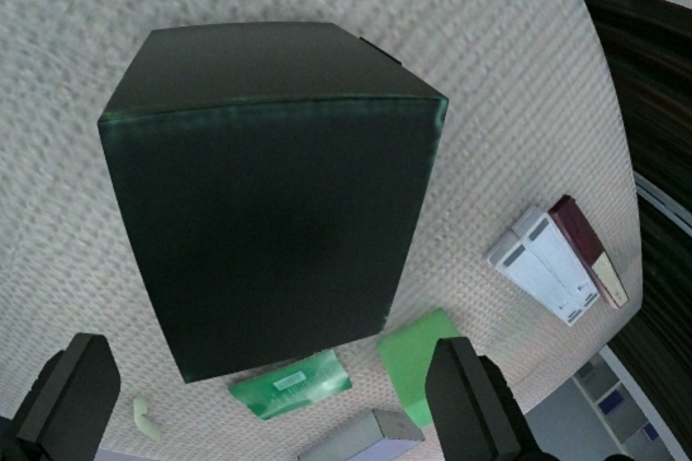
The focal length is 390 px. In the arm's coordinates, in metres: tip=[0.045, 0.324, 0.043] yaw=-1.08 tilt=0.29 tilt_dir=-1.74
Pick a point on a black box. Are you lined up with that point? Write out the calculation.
Black box: pixel (236, 265)
Going straight down, the gripper lands at: (256, 296)
Offset right in the image: about -0.005 m
Offset up in the image: about 0.015 m
Image right, in the arm's axes = (cos(yaw), sin(yaw)) = (cos(-1.08), sin(-1.08)) = (0.471, -0.882)
Image up, in the arm's axes = (-sin(yaw), cos(yaw)) = (0.882, 0.471)
Move = offset right * image right + offset up * image up = -0.005 * (0.471, -0.882) + 0.015 * (0.882, 0.471) = (0.011, 0.011) m
Target = tip + move = (0.045, 0.324) + (0.011, 0.011) = (0.056, 0.335) m
Length of the move = sqrt(0.011^2 + 0.011^2) = 0.016 m
Lined up (within 0.02 m)? 0.016 < 0.02, so yes
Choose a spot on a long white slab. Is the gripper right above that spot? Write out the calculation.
Long white slab: pixel (516, 252)
Going straight down, the gripper lands at: (256, 296)
Offset right in the image: about 0.213 m
Offset up in the image: about -0.097 m (measured parallel to the ground, though from here the point appears above the landing spot)
Image right, in the arm's axes = (cos(yaw), sin(yaw)) = (cos(-1.08), sin(-1.08)) = (0.471, -0.882)
Image up, in the arm's axes = (-sin(yaw), cos(yaw)) = (0.882, 0.471)
Move = offset right * image right + offset up * image up = 0.213 * (0.471, -0.882) + (-0.097) * (0.882, 0.471) = (0.015, -0.234) m
Target = tip + move = (0.045, 0.324) + (0.015, -0.234) = (0.060, 0.090) m
Length of the move = sqrt(0.015^2 + (-0.234)^2) = 0.234 m
Lined up (within 0.02 m)? 0.234 >= 0.02, so no
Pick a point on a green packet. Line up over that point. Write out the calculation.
Green packet: pixel (274, 385)
Going straight down, the gripper lands at: (256, 296)
Offset right in the image: about 0.016 m
Offset up in the image: about -0.209 m
Image right, in the arm's axes = (cos(yaw), sin(yaw)) = (cos(-1.08), sin(-1.08)) = (0.471, -0.882)
Image up, in the arm's axes = (-sin(yaw), cos(yaw)) = (0.882, 0.471)
Move = offset right * image right + offset up * image up = 0.016 * (0.471, -0.882) + (-0.209) * (0.882, 0.471) = (-0.177, -0.113) m
Target = tip + move = (0.045, 0.324) + (-0.177, -0.113) = (-0.132, 0.211) m
Length of the move = sqrt((-0.177)^2 + (-0.113)^2) = 0.210 m
Lined up already (within 0.02 m)? 0.210 >= 0.02, so no
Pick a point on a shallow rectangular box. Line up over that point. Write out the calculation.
Shallow rectangular box: pixel (377, 448)
Going straight down, the gripper lands at: (256, 296)
Offset right in the image: about 0.124 m
Offset up in the image: about -0.354 m
Image right, in the arm's axes = (cos(yaw), sin(yaw)) = (cos(-1.08), sin(-1.08)) = (0.471, -0.882)
Image up, in the arm's axes = (-sin(yaw), cos(yaw)) = (0.882, 0.471)
Move = offset right * image right + offset up * image up = 0.124 * (0.471, -0.882) + (-0.354) * (0.882, 0.471) = (-0.254, -0.276) m
Target = tip + move = (0.045, 0.324) + (-0.254, -0.276) = (-0.209, 0.048) m
Length of the move = sqrt((-0.254)^2 + (-0.276)^2) = 0.375 m
Lined up already (within 0.02 m)? 0.375 >= 0.02, so no
